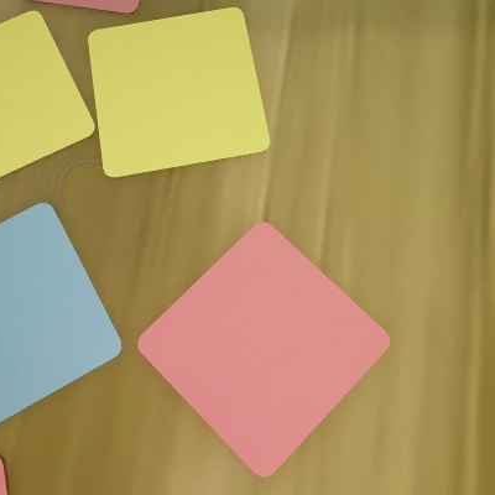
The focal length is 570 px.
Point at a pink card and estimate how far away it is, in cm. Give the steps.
Location: (251, 349)
Edges: (198, 413), (330, 281)
Size in pixels = √((330 − 198)² + (413 − 281)²) = 187 px
Real size ≈ 7.6 cm
Distance = focal length × real size / size in pixels = 570 × 7.6 / 187 = 23.2 cm
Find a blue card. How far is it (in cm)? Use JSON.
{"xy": [48, 324], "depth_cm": 23.6}
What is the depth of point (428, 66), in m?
0.268
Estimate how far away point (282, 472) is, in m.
0.221
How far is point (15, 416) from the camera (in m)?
0.228
